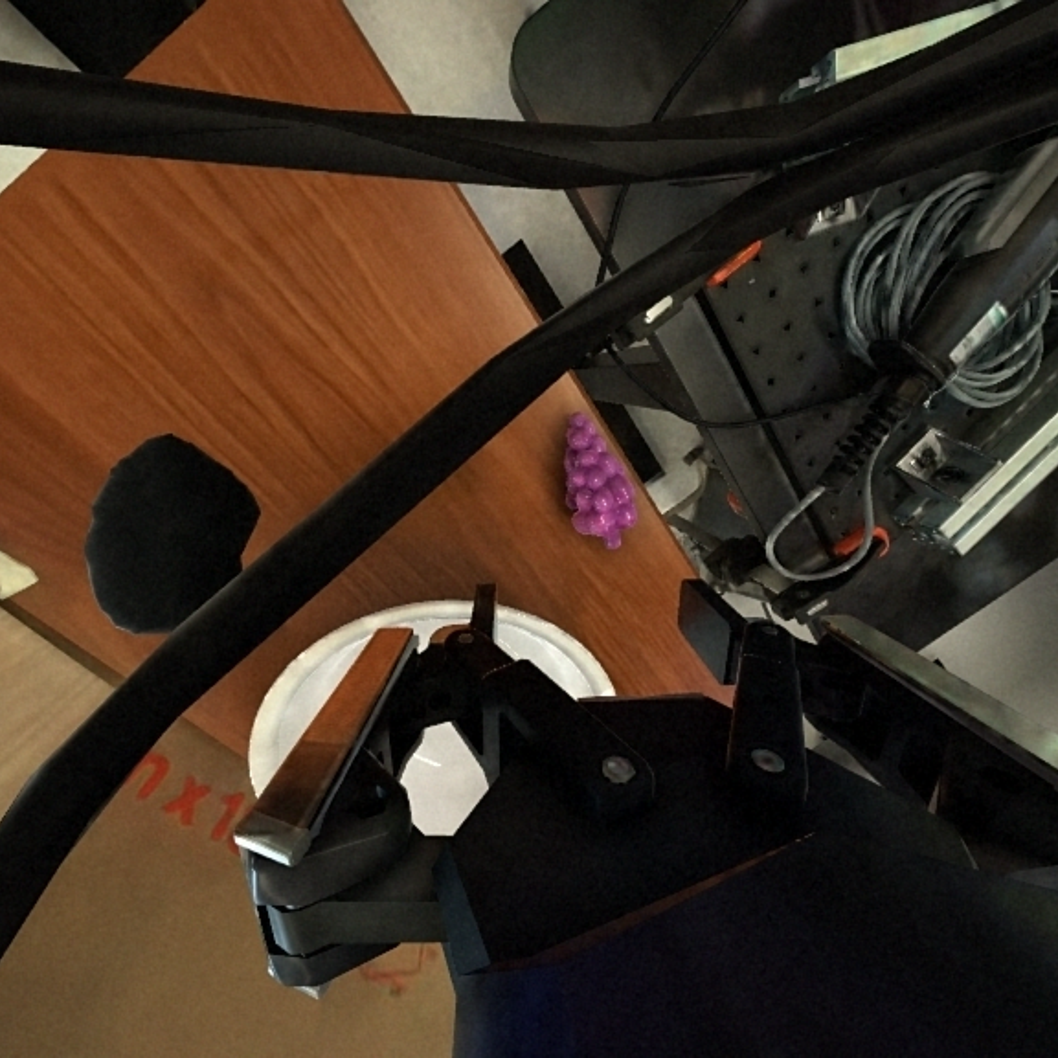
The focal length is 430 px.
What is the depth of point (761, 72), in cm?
25.7
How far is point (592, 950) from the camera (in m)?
0.037
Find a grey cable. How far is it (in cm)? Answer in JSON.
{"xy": [867, 465], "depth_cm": 33.0}
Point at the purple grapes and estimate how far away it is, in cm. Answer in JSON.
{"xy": [599, 485], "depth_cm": 24.2}
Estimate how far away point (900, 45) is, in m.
0.216
